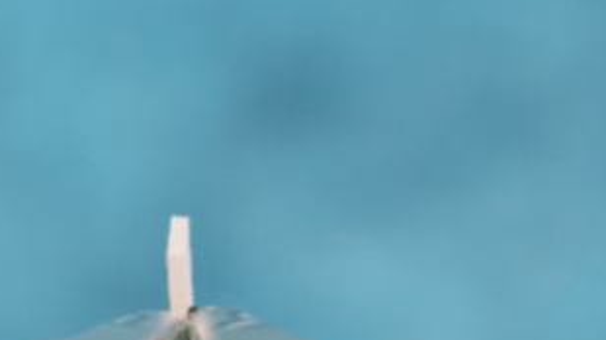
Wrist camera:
(1) distance camera point (x=325, y=272)
(1) 2.0 centimetres
(2) 19.7 centimetres
(3) 9.2 centimetres
(4) 4.3 centimetres
Solution: (2) 19.7 centimetres
(2) What is the direct line distance between point (x=262, y=178) and point (x=362, y=63)?
Solution: 1.8 centimetres
(3) From where this photo was taken, how far away is point (x=188, y=192)?
(1) 1.8 centimetres
(2) 8.7 centimetres
(3) 4.0 centimetres
(4) 18.9 centimetres
Solution: (4) 18.9 centimetres
(4) Determine whether point (x=476, y=243) is located at a distance greater than 40 centimetres from the camera.
(1) No
(2) Yes
Solution: (1) No
(5) What's the depth to point (x=300, y=135)?
(1) 3.9 centimetres
(2) 18.6 centimetres
(3) 8.5 centimetres
Solution: (2) 18.6 centimetres
(6) How far away does point (x=362, y=63) sit from the point where this was shot?
(1) 18.1 centimetres
(2) 31.0 centimetres
(3) 10.6 centimetres
Solution: (1) 18.1 centimetres
(7) Work out how far point (x=262, y=178) is from the camera's viewpoint.
(1) 31.5 centimetres
(2) 11.3 centimetres
(3) 18.9 centimetres
(4) 6.8 centimetres
Solution: (3) 18.9 centimetres
